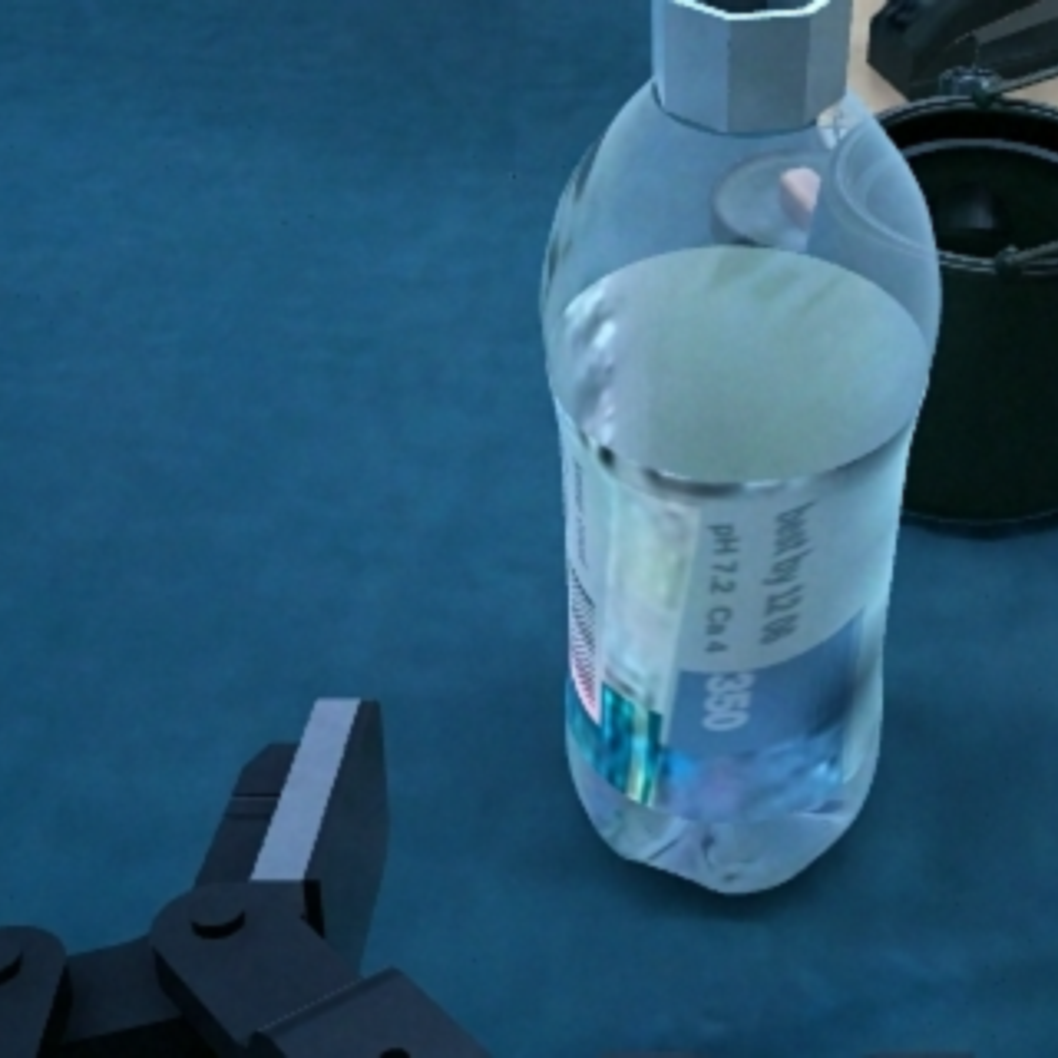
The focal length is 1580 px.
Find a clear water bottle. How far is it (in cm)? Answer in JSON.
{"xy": [775, 467], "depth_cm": 21.7}
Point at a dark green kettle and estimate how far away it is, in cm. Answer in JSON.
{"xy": [1000, 213], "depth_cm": 39.3}
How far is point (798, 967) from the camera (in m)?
0.287
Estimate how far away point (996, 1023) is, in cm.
27.9
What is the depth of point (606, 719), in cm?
27.1
